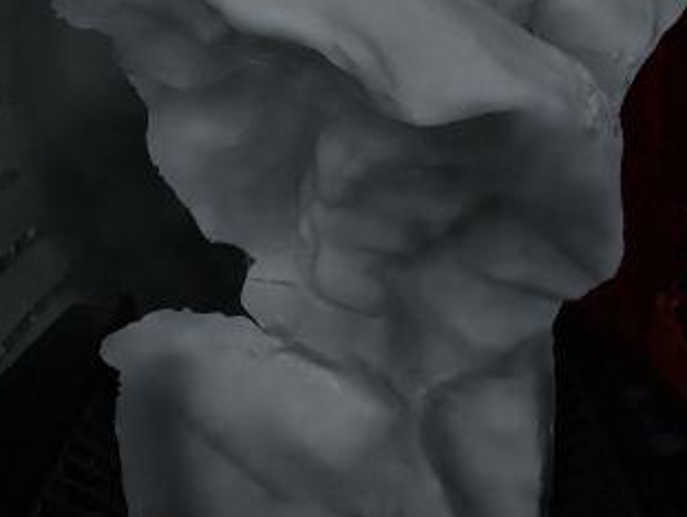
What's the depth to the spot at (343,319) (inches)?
4.4 inches
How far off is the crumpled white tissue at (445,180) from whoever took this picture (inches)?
3.8 inches
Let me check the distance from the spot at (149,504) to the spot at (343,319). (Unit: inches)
1.0 inches
